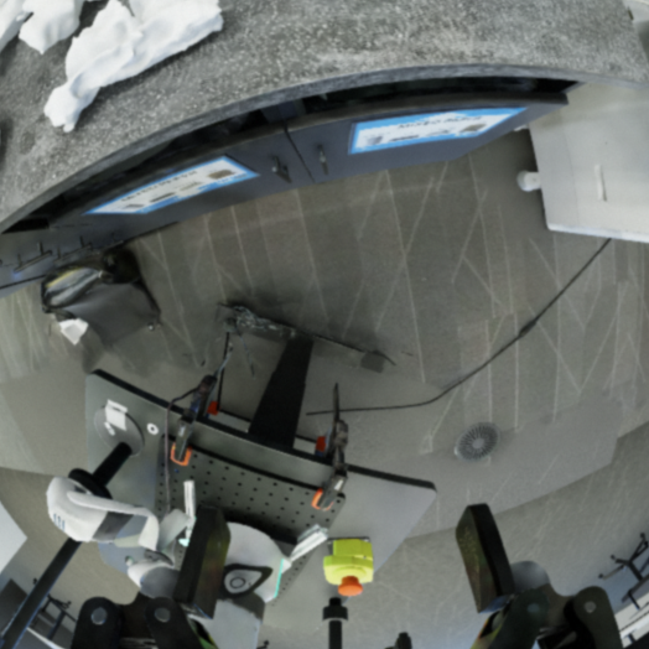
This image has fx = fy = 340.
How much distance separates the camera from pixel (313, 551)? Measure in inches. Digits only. 20
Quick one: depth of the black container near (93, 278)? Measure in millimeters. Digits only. 925
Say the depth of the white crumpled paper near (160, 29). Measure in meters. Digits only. 0.18
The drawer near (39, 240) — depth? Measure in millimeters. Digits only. 505
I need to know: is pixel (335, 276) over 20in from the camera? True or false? True
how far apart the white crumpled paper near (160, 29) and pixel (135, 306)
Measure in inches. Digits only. 46
